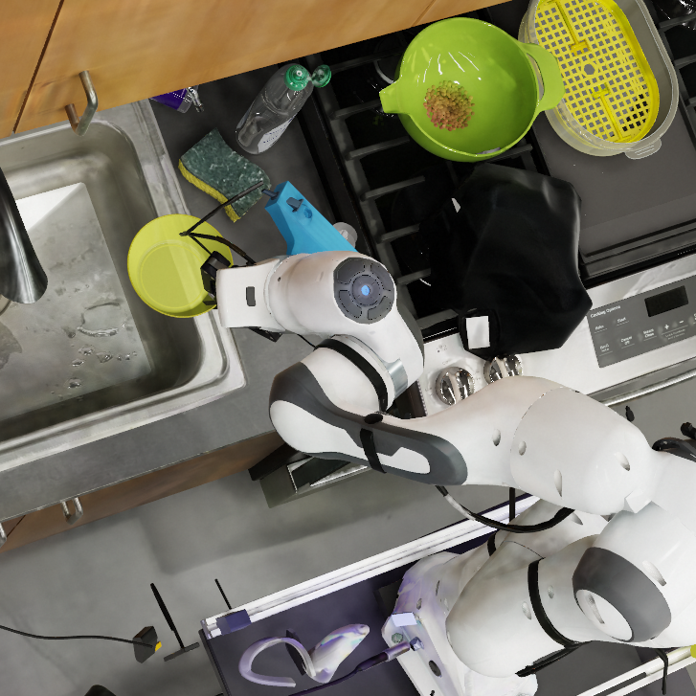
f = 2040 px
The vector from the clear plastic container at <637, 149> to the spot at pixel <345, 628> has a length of 0.75 m.
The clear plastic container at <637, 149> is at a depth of 2.67 m.
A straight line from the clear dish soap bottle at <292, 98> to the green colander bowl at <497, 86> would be 0.31 m long.
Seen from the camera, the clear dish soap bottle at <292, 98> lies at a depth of 2.51 m.
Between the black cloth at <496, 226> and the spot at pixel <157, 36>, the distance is 0.70 m.
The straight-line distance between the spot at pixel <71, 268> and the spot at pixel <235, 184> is 0.26 m.
